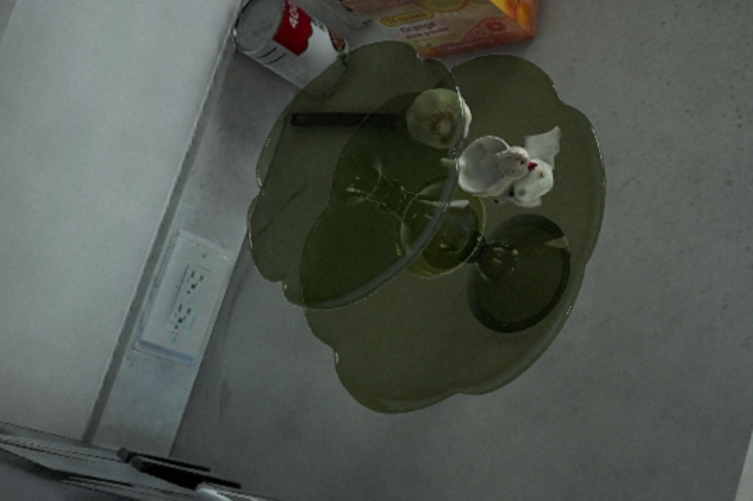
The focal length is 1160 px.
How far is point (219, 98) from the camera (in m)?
1.248
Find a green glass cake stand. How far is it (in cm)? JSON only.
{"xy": [335, 214], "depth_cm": 88.6}
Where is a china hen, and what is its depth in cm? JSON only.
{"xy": [494, 178], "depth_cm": 93.8}
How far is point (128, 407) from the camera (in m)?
1.204
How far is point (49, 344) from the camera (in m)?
1.153
